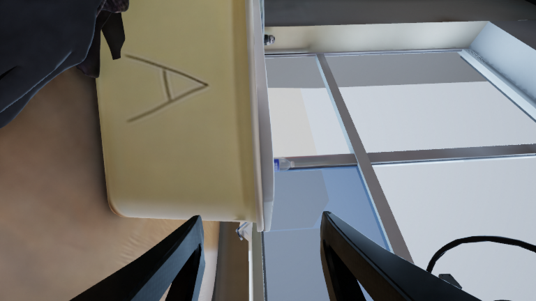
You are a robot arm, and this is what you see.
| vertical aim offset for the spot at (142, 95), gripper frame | 4.0 cm up. |
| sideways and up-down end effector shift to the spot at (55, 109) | 15.1 cm left; 3.6 cm up. |
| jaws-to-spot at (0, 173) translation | 15.0 cm left; 1.0 cm up; 3.9 cm forward. |
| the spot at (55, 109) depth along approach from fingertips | 8.8 cm. |
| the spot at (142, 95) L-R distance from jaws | 10.5 cm left. |
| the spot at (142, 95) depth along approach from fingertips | 12.6 cm. |
